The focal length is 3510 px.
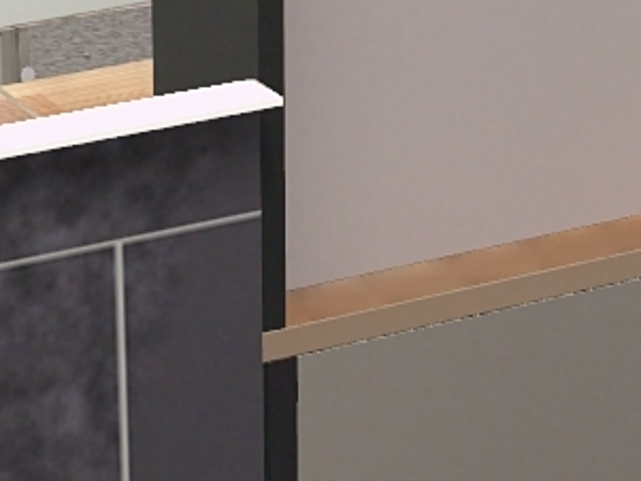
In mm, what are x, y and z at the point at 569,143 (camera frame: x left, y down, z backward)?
(-96, -37, -1350)

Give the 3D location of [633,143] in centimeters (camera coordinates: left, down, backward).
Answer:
(-12.2, -3.8, -136.5)

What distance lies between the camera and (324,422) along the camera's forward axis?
4.271ft

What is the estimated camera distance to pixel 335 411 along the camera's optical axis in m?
1.302

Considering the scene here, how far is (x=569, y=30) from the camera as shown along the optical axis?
4.371 feet

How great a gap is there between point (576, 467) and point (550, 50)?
6.51 inches

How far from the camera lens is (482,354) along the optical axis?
1.327 m

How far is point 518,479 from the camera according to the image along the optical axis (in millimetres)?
1356

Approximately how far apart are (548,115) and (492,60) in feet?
0.120

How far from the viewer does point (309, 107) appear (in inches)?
50.67

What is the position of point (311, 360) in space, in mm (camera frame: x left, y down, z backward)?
(3, 44, -1289)

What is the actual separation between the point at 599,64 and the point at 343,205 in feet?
0.386

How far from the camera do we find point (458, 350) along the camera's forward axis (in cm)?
132.1

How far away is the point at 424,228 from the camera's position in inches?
52.39

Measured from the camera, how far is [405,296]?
4.281 feet
